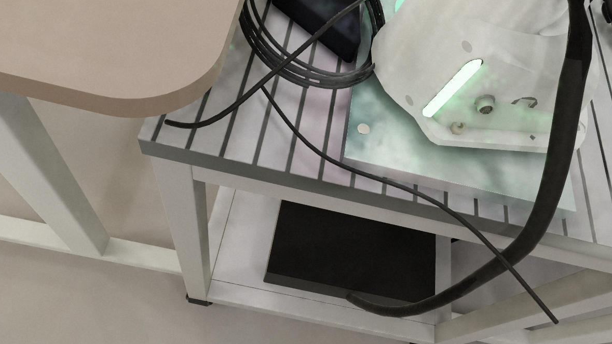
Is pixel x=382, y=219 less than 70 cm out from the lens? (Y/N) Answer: Y.
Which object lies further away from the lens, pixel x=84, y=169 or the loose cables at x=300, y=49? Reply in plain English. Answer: Out of pixel x=84, y=169 and the loose cables at x=300, y=49, the one further from the camera is pixel x=84, y=169.
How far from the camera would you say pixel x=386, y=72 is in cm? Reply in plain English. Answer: The z-distance from the camera to pixel x=386, y=72 is 40.0 cm.
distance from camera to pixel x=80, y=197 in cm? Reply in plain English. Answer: The camera sees pixel x=80, y=197 at a depth of 77.9 cm.
